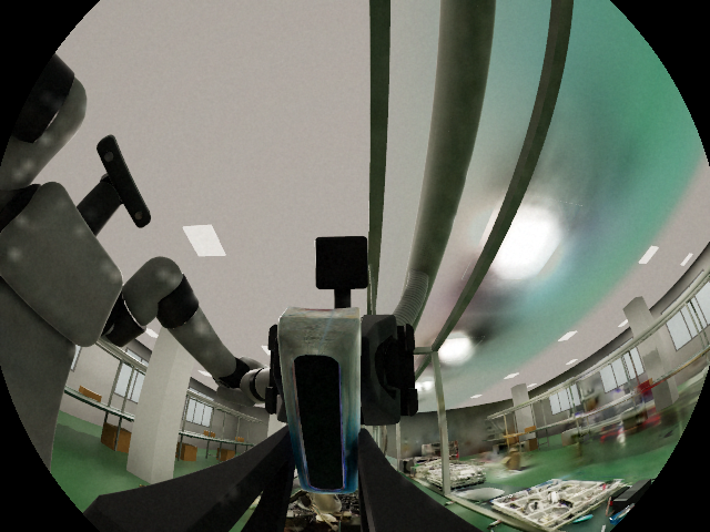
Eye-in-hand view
The distance of the plastic case at [317, 325] from the trays at [469, 464] is about 1752 mm.
Between the trays at [469, 464] and the surface at [263, 473], the lens is nearest to the surface at [263, 473].
The Euclidean distance from the surface at [168, 273] to the surface at [311, 375] measures 381 mm.
